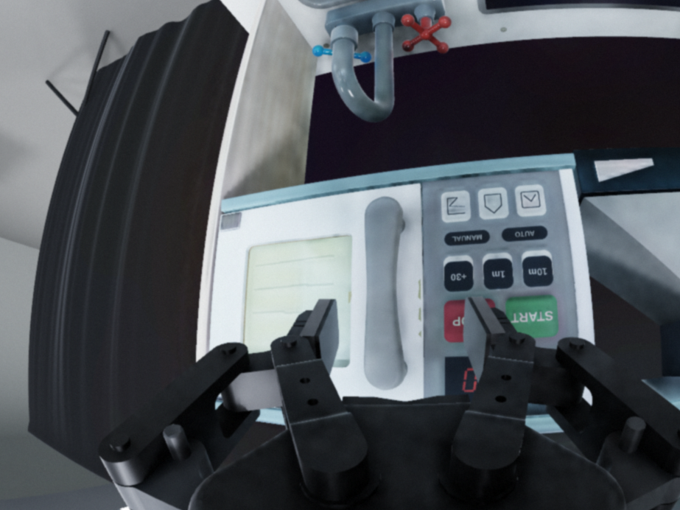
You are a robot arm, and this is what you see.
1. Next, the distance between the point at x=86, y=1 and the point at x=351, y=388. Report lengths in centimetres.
165.6cm.
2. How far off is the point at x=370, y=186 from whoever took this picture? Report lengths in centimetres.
22.9cm.
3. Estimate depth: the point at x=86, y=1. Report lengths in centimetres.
103.3cm.
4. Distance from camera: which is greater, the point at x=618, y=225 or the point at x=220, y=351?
The point at x=618, y=225.
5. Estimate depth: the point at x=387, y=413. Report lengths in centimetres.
8.2cm.
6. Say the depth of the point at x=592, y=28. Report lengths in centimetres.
32.9cm.
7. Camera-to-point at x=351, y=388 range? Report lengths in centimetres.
20.3cm.
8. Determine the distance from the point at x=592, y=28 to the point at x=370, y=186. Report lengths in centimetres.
37.0cm.
